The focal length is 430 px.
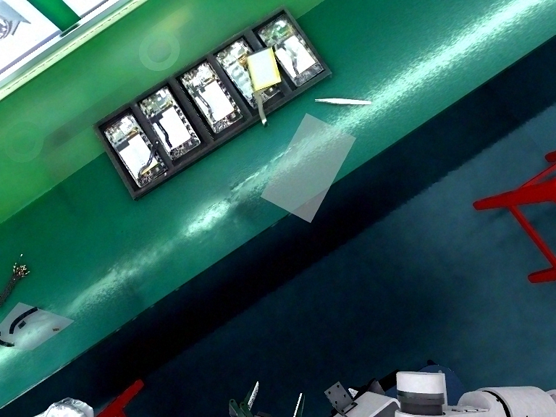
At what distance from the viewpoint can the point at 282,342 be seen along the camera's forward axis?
1.579 meters

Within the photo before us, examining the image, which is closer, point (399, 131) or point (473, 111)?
point (399, 131)

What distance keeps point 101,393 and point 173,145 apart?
3.862 feet

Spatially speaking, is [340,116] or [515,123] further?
[515,123]

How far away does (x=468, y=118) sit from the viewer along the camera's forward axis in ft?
5.297

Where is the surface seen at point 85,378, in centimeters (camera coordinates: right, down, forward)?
(-73.7, 65.3, 163.4)

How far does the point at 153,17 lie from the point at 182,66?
14.3cm

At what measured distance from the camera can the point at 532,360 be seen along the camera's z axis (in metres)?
1.488

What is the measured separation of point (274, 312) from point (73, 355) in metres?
0.810

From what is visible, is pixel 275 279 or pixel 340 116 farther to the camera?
pixel 275 279

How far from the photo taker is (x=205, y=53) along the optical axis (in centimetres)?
94.0

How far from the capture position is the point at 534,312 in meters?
1.506

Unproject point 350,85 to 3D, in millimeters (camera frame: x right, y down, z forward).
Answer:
(156, -267, 922)

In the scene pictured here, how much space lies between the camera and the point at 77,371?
64.61 inches

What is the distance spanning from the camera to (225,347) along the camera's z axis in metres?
1.597

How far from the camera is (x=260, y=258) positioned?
1.626 metres

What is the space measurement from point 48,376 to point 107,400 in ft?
2.653
